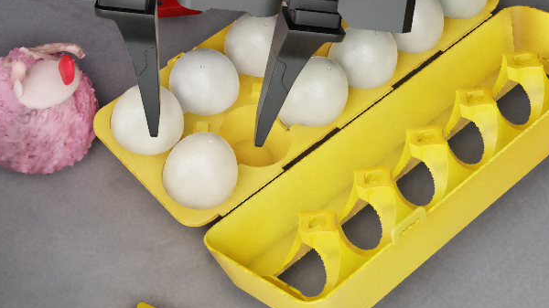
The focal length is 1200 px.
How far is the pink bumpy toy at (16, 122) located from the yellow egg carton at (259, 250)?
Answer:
about 15.1cm
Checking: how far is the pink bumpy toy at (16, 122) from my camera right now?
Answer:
about 66.1cm
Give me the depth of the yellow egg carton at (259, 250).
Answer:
about 67.6cm
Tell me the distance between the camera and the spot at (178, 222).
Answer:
about 68.3cm
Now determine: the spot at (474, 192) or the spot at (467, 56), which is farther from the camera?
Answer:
the spot at (467, 56)
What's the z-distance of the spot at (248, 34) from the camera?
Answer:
about 69.3cm
